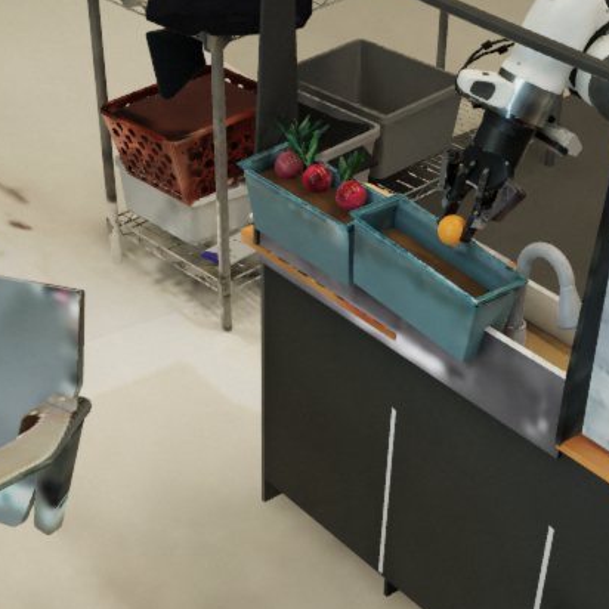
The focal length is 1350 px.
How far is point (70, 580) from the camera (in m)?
2.459
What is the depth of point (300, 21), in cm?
264.3
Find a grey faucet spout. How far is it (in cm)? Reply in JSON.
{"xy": [524, 263], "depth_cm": 184.1}
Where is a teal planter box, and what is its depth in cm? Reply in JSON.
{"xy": [479, 296], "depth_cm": 187.8}
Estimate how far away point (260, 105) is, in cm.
208.8
